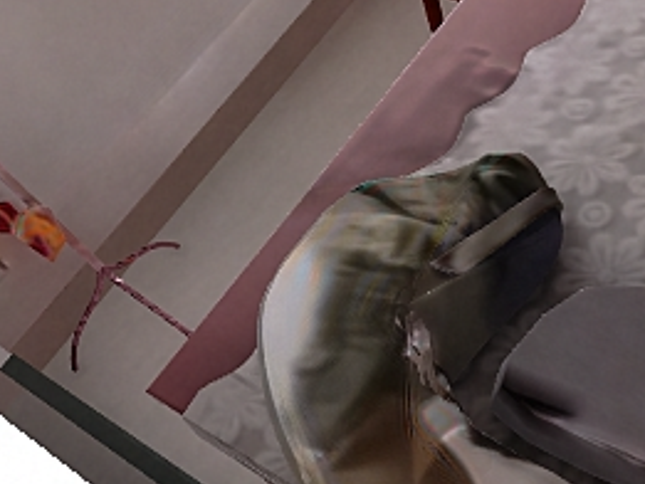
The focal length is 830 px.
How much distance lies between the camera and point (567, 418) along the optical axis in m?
0.581

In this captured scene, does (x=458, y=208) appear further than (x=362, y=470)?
Yes

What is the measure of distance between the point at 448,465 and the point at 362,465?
62 millimetres

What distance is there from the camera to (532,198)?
724 mm

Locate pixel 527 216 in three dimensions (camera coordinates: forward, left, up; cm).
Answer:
(70.9, -17.7, 2.1)

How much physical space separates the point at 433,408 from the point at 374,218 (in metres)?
0.202

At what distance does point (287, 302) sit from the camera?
0.684 meters

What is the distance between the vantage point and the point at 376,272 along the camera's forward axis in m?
0.676

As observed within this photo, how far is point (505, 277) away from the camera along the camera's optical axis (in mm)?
678

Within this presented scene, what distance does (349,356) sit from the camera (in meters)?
0.627

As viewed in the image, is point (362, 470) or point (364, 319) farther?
point (364, 319)

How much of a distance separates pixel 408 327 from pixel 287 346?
0.320 ft

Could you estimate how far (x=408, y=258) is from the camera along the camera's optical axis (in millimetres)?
685

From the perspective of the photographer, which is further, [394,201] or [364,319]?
[394,201]

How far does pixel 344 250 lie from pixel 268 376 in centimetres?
12.8

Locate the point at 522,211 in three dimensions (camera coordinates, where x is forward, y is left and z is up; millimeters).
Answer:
(713, -174, 25)

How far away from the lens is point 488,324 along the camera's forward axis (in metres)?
0.696
